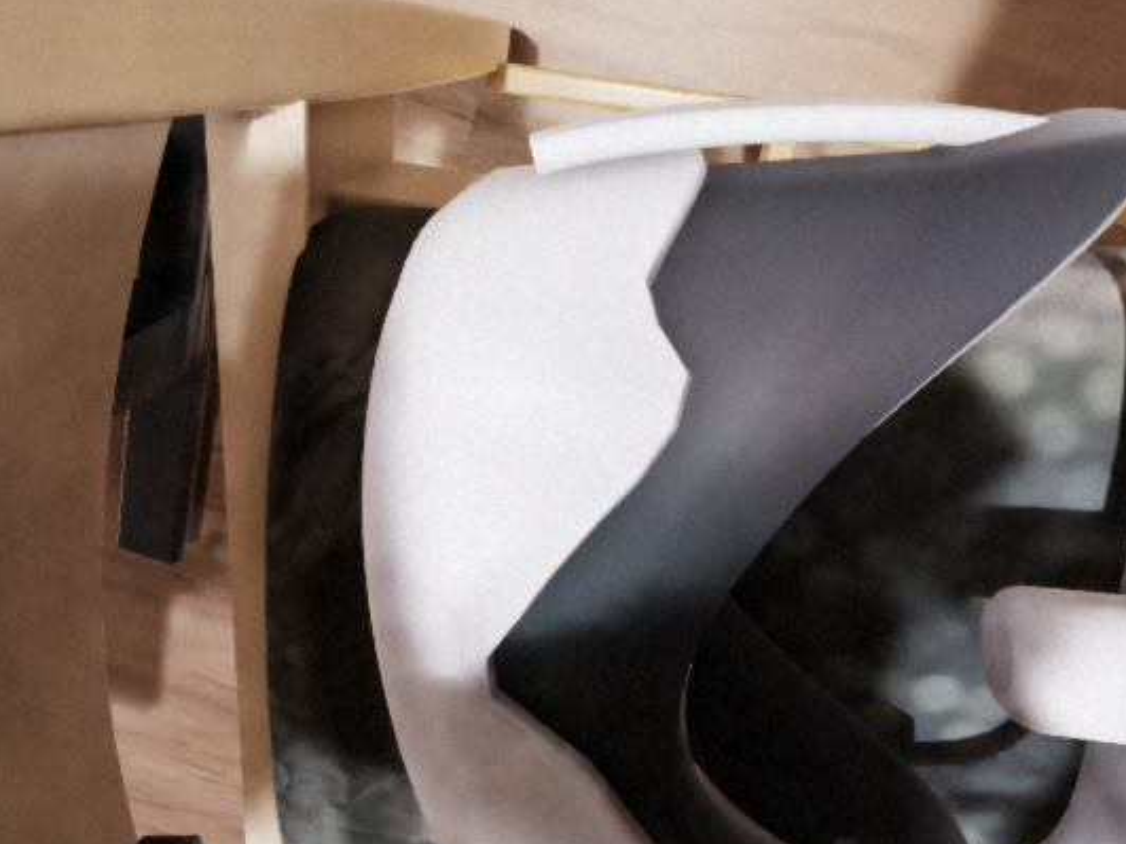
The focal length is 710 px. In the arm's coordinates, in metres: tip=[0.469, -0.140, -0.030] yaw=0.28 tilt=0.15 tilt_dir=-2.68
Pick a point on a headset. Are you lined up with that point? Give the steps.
Headset: pixel (561, 358)
Going straight down, the gripper lands at: (541, 709)
Error right in the image ≈ 0.004 m
Error up in the image ≈ 0.067 m
Image right, in the arm's axes = (cos(yaw), sin(yaw)) = (cos(0.28), sin(0.28)) = (0.961, 0.276)
Image up, in the arm's axes = (-sin(yaw), cos(yaw)) = (-0.276, 0.961)
Move = error right · image right + error up · image up = 0.004 · (0.961, 0.276) + 0.067 · (-0.276, 0.961) = (-0.015, 0.065) m
New position = tip + move = (0.469, -0.140) + (-0.015, 0.065) = (0.454, -0.075) m
Length of the move = √((-0.015)² + 0.065²) = 0.067 m
Lined up (within 0.02 m)? 0.067 ≥ 0.02, so no
